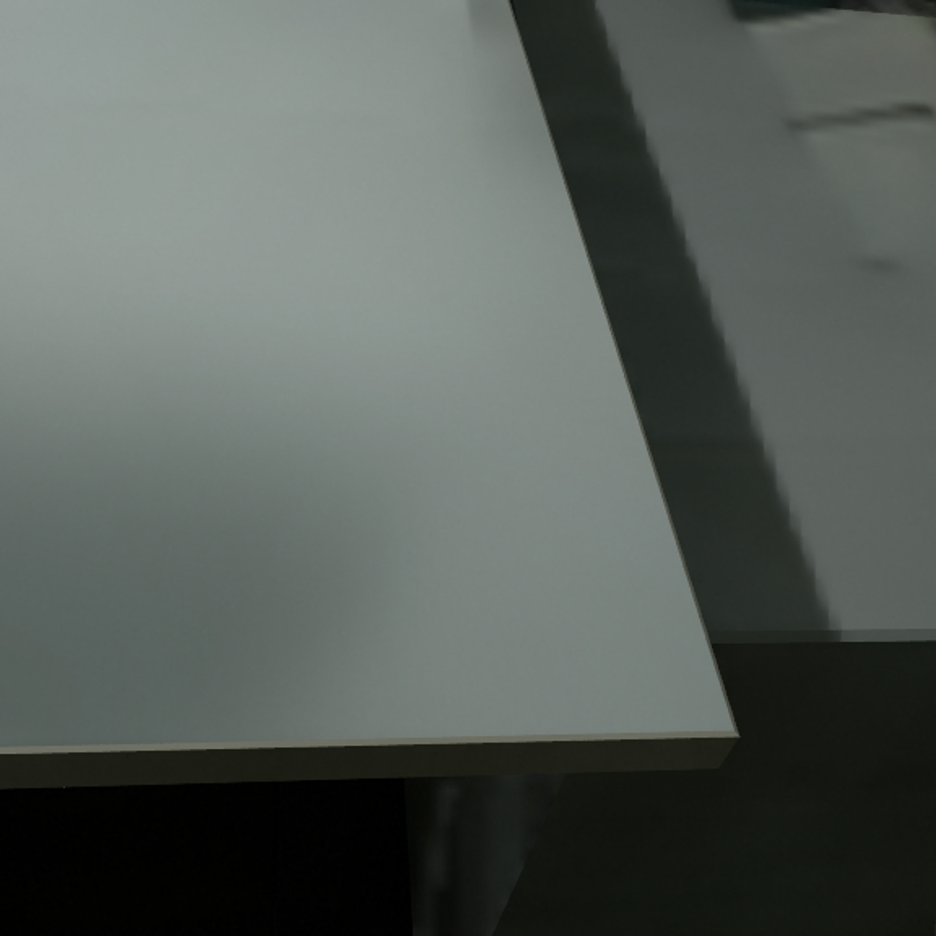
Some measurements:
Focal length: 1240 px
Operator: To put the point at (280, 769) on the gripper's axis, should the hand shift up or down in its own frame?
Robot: Down
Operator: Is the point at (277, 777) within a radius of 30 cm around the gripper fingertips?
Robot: Yes
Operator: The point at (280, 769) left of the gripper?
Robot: Yes
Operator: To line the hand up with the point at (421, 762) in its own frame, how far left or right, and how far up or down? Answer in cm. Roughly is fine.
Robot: Left: 1 cm, then down: 10 cm
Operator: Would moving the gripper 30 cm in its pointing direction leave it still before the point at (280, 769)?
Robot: No
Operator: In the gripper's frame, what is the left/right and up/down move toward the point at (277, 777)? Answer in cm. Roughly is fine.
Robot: Left: 4 cm, then down: 10 cm
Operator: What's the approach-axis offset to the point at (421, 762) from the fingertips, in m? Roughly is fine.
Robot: 0.14 m
